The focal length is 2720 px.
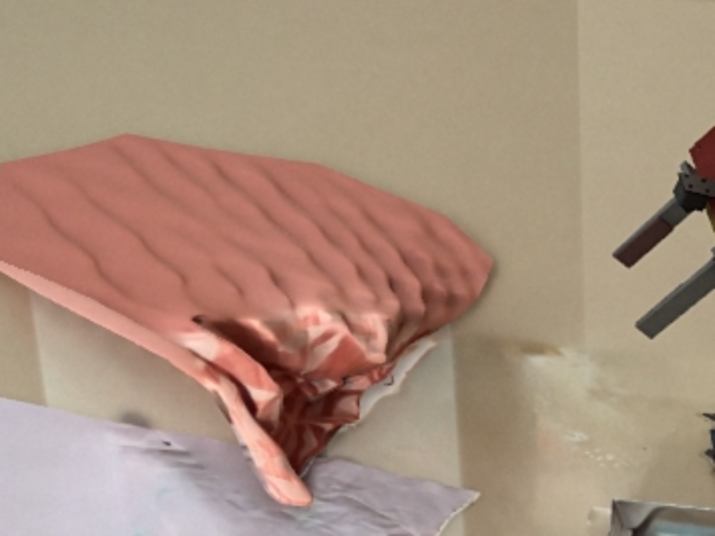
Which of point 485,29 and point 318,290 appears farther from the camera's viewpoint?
point 485,29

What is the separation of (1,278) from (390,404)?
0.55 meters

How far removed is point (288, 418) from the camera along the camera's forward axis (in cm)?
298.2

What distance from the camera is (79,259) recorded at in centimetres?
320.0

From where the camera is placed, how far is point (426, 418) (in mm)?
3002

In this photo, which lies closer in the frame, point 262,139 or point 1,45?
point 262,139

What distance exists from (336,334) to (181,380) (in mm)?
209

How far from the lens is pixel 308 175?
336.5cm

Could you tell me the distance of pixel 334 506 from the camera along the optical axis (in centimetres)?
289.9

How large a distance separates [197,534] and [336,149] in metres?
0.71

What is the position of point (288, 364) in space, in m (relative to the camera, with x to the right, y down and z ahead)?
(-0.076, 0.106, 2.982)

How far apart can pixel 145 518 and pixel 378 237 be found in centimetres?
48.5

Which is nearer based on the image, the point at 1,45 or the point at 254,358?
the point at 254,358

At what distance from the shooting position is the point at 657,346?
306.2cm

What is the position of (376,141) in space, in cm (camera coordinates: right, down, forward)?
(2.4, -15.9, 343.5)

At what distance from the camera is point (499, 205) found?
330.2 cm

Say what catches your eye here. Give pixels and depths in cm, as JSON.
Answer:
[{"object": "pinkish-red cloth", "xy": [207, 231], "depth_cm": 320.4}]

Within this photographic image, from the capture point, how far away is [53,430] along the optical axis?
9.989 feet
